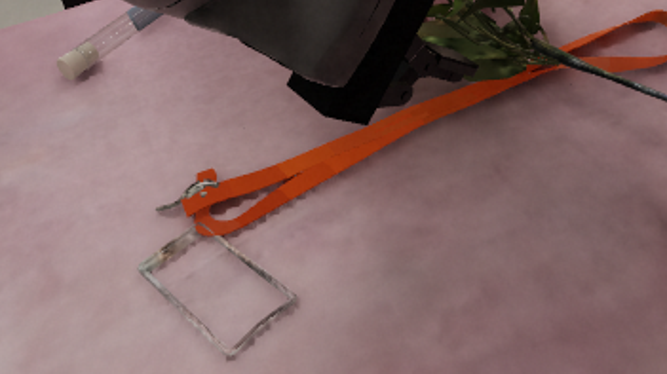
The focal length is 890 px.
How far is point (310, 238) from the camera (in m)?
0.544
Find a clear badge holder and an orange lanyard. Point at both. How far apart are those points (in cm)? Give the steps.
Clear badge holder: at (236, 300), depth ≈ 51.3 cm
Orange lanyard: at (403, 120), depth ≈ 61.1 cm
Offset in the image plane ≈ 15.0 cm
Depth offset = 61.1 - 51.3 = 9.8 cm
Total distance = √(offset in the image plane² + depth offset²) = √(15.0² + 9.8²) = 17.9 cm
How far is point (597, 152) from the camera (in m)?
0.563
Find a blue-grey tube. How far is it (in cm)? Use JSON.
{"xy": [97, 46], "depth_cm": 72.0}
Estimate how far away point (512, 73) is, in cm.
61.5
